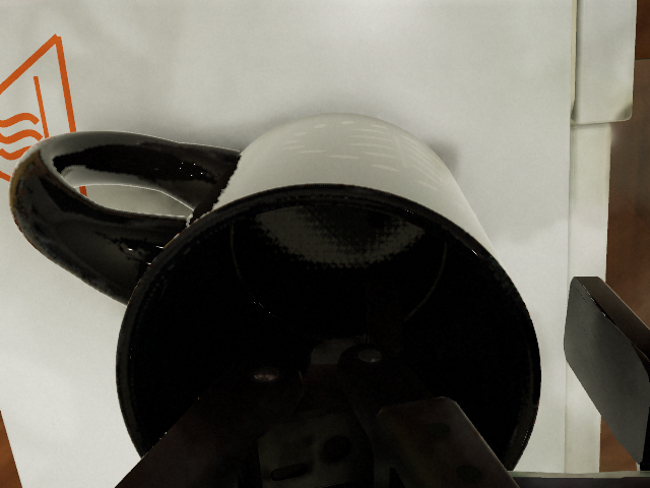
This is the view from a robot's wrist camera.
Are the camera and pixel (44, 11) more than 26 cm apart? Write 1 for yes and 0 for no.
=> 0
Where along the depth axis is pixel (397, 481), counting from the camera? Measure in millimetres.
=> 99
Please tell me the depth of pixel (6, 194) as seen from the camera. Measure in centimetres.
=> 22.5
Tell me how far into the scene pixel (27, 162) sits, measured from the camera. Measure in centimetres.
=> 15.0
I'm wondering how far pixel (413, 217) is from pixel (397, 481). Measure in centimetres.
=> 4.5
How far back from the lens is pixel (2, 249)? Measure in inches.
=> 9.1
